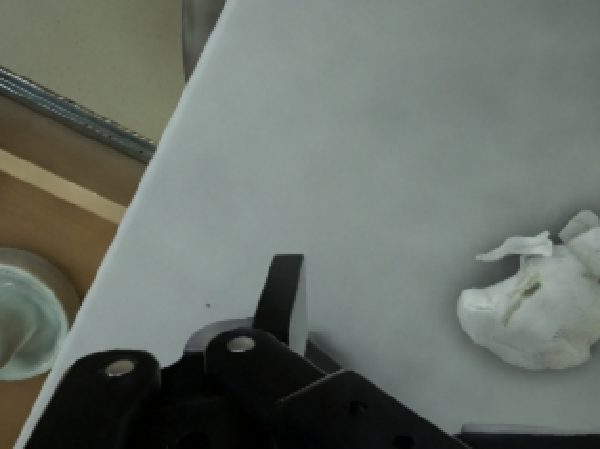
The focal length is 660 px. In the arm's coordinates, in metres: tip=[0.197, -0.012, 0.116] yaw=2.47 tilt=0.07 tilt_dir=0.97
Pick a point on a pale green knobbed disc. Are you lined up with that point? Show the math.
Pale green knobbed disc: at (16, 333)
Spot straight below the gripper: (428, 127)
Error right in the image ≈ -0.268 m
Error up in the image ≈ -0.185 m
Image right, in the arm's axes = (cos(yaw), sin(yaw)) = (cos(2.47), sin(2.47)) = (-0.783, 0.622)
Image up, in the arm's axes = (-sin(yaw), cos(yaw)) = (-0.622, -0.783)
Move = error right × image right + error up × image up = -0.268 × (-0.783, 0.622) + (-0.185) × (-0.622, -0.783) = (0.325, -0.022) m
Target = tip + move = (0.197, -0.012) + (0.325, -0.022) = (0.522, -0.034) m
Distance to move = √(0.325² + (-0.022)²) = 0.326 m
Lined up (within 0.02 m)? 0.326 ≥ 0.02, so no
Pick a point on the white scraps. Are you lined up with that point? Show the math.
White scraps: at (535, 333)
Spot straight below the gripper: (428, 127)
Error right in the image ≈ 0.047 m
Error up in the image ≈ -0.087 m
Image right, in the arm's axes = (cos(yaw), sin(yaw)) = (cos(2.47), sin(2.47)) = (-0.783, 0.622)
Image up, in the arm's axes = (-sin(yaw), cos(yaw)) = (-0.622, -0.783)
Move = error right × image right + error up × image up = 0.047 × (-0.783, 0.622) + (-0.087) × (-0.622, -0.783) = (0.017, 0.097) m
Target = tip + move = (0.197, -0.012) + (0.017, 0.097) = (0.214, 0.085) m
Distance to move = √(0.017² + 0.097²) = 0.098 m
Lined up (within 0.02 m)? 0.098 ≥ 0.02, so no
